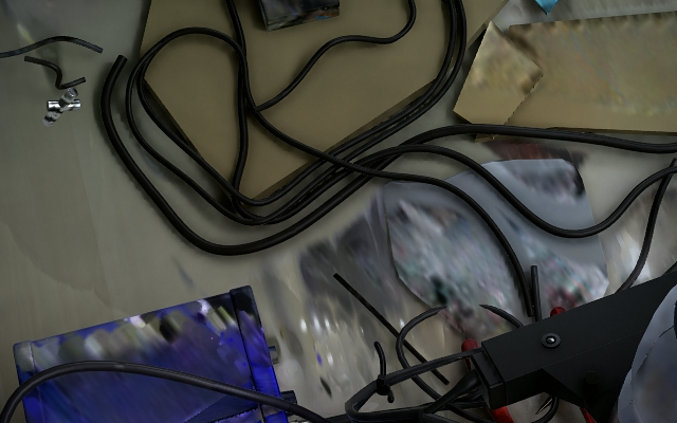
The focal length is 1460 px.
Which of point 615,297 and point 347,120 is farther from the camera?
point 347,120

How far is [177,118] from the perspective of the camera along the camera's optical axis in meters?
1.122

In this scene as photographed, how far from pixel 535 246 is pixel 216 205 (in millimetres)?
238

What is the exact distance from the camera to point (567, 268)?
1.066 metres

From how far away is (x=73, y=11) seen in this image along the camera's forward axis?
3.892 feet

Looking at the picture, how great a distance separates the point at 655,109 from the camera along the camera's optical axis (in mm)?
1130

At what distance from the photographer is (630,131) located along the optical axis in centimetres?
112.3

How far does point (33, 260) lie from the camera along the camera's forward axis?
107.9 cm

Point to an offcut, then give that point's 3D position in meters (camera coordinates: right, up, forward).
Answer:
(494, 97), at (0.121, 0.088, 1.132)

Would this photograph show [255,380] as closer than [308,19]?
Yes

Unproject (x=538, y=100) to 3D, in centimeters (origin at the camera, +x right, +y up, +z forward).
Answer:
(15.6, 8.6, 113.4)

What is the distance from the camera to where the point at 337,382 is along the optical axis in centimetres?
103.2

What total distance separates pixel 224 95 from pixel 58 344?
11.78 inches

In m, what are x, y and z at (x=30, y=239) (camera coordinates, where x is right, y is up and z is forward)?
(-0.230, -0.021, 1.087)

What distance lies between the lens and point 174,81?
1138mm

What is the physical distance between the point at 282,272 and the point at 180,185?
0.355 feet

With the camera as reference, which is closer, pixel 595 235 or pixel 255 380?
pixel 255 380

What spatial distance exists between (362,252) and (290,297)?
64 mm
